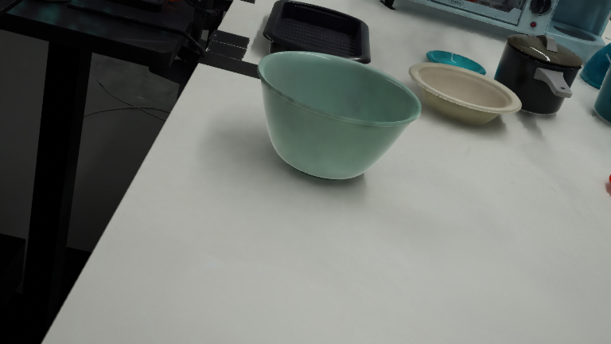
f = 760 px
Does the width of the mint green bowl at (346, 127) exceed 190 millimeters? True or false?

false

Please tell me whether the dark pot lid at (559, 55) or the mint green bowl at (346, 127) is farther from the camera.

dark pot lid

